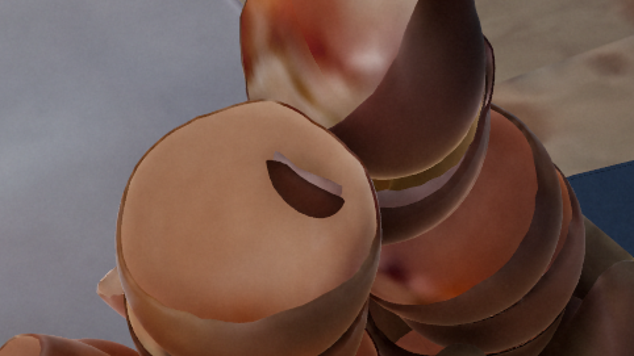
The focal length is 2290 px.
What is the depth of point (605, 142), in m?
1.851
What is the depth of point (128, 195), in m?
0.405
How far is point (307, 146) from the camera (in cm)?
41.2
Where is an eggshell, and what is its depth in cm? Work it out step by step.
Pixel: (209, 275)
Edges: (121, 282), (377, 200)
Apparent span = √((377 - 121)² + (282 - 200)²) = 269 px
Physical span ≈ 4.9 cm
Distance from the camera = focal length × physical span / apparent span = 2290 × 4.9 / 269 = 41.7 cm
